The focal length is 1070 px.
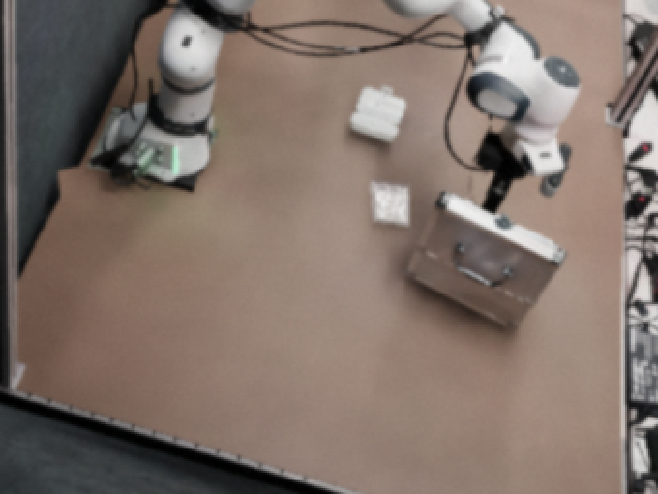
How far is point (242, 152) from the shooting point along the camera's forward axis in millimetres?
2352

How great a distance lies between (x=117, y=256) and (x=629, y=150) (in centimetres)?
129.7

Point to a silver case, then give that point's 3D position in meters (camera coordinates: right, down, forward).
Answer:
(459, 250), at (0.241, 0.007, 2.029)

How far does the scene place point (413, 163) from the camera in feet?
8.027

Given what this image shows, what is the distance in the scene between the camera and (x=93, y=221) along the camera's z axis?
2135 millimetres

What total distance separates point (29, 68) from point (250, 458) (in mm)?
781

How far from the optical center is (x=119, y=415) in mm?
1875

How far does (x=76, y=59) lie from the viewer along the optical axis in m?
2.137

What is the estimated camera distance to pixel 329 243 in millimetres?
2242

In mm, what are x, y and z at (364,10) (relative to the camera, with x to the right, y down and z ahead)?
(89, -607, 2764)

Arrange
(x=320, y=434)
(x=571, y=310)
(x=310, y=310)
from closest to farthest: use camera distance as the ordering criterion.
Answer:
(x=320, y=434)
(x=310, y=310)
(x=571, y=310)

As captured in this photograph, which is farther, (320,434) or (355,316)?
(355,316)

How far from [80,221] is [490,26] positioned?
881 mm

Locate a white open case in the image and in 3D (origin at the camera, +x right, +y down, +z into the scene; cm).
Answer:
(378,109), at (11.2, -32.0, 250.5)

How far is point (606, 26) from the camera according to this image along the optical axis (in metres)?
2.936

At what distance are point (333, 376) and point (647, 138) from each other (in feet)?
3.720

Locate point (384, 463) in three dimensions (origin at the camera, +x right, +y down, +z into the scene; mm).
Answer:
(97, 390, 1941)

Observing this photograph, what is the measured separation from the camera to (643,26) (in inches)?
115.83
